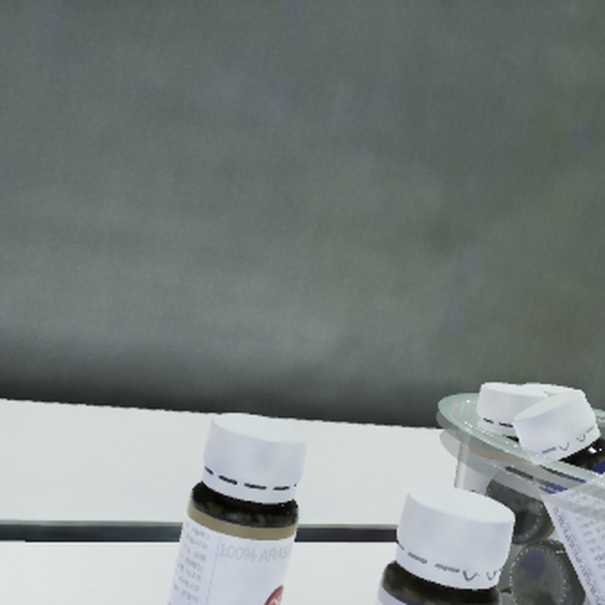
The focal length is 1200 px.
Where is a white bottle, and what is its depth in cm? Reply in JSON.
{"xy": [243, 548], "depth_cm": 24.9}
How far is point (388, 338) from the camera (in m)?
0.692
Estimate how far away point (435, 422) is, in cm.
72.4
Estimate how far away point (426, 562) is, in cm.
22.5
